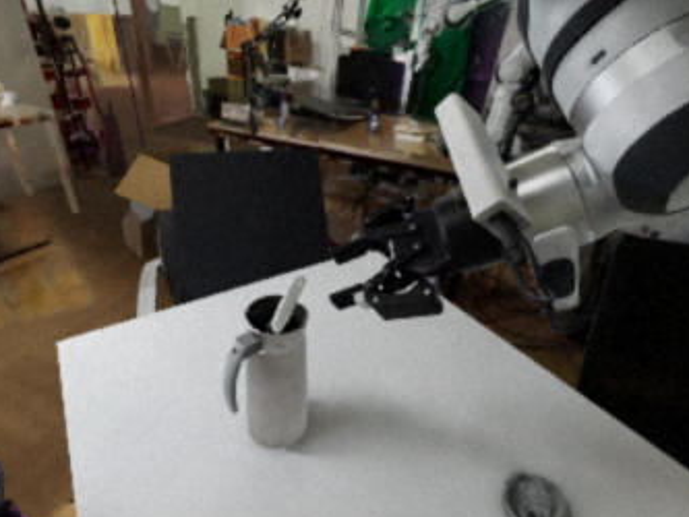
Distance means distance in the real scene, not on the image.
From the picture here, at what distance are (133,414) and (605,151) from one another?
0.69 m

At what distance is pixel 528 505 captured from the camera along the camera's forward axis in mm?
538

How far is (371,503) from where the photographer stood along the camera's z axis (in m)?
0.53

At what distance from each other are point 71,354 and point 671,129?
869mm

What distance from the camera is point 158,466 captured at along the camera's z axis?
53.7 cm

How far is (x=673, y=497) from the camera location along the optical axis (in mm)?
596

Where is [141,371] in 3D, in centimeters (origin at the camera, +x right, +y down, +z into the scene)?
(-37.4, 20.7, 67.5)

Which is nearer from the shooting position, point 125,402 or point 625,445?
point 125,402

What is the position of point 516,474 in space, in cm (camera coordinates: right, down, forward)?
(24.3, 31.4, 57.3)

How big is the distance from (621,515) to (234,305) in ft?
2.45

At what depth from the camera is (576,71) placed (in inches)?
9.68

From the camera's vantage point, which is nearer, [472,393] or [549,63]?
[549,63]

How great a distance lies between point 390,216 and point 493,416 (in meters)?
0.46

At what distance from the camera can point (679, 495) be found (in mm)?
600

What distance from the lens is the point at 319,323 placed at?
83.7 centimetres

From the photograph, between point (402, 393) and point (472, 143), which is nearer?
point (472, 143)

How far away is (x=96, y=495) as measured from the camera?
0.49 m
